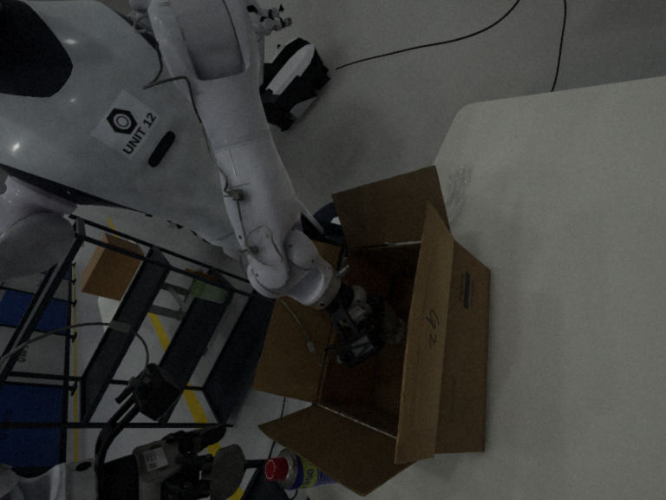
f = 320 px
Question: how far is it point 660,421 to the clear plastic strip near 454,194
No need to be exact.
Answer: around 49 cm

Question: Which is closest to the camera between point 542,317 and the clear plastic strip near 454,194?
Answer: point 542,317

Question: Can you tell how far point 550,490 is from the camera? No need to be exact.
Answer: around 44 cm

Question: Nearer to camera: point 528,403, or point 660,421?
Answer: point 660,421

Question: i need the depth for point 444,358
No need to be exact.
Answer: around 45 cm

